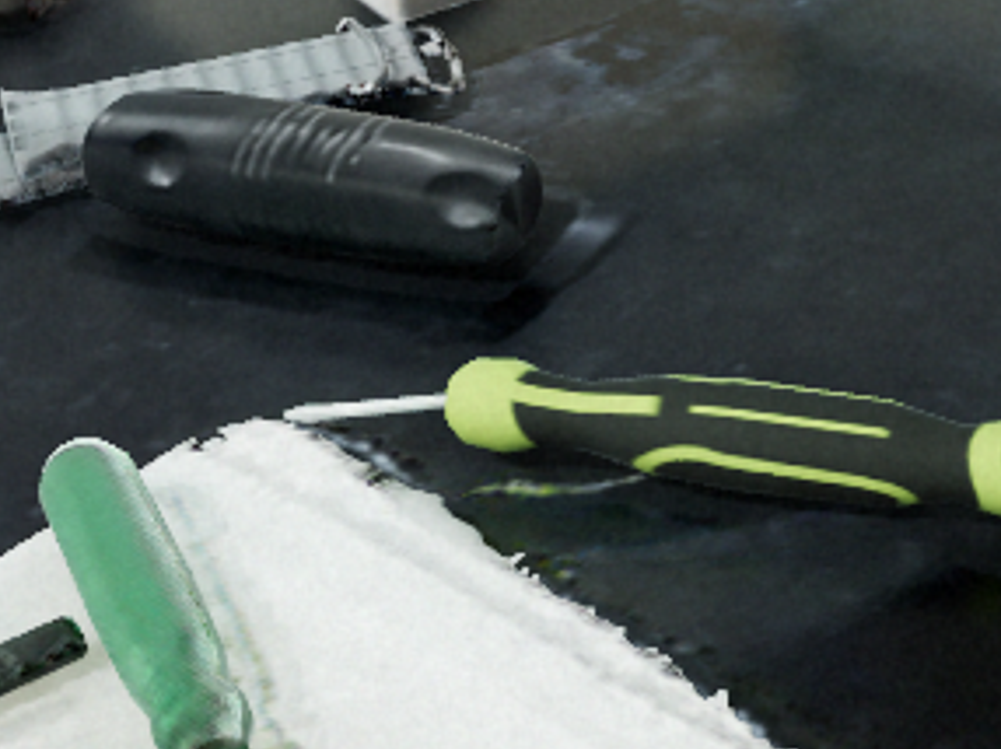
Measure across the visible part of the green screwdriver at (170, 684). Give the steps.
Actual size ≈ 1.2 cm
Edges: (133, 703), (226, 656)
Size in pixels = √((226 − 133)² + (703 − 656)²) = 104 px
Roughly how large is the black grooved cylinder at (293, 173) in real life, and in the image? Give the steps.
Actual size ≈ 7.8 cm
Edges: (84, 139), (538, 214)
Size in pixels = √((538 − 84)² + (214 − 139)²) = 460 px
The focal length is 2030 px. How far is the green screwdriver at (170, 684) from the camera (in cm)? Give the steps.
Distance from the camera = focal length × actual size / size in pixels = 2030 × 1.2 / 104 = 23.4 cm
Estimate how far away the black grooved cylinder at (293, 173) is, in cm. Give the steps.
Distance from the camera = focal length × actual size / size in pixels = 2030 × 7.8 / 460 = 34.4 cm
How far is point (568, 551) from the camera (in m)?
0.272
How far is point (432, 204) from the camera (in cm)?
31.4
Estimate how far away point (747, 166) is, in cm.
35.1
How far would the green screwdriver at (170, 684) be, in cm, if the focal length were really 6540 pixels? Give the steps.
Distance from the camera = focal length × actual size / size in pixels = 6540 × 1.2 / 104 = 75.5 cm
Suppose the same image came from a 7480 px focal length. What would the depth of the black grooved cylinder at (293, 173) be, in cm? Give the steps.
Distance from the camera = focal length × actual size / size in pixels = 7480 × 7.8 / 460 = 126.8 cm
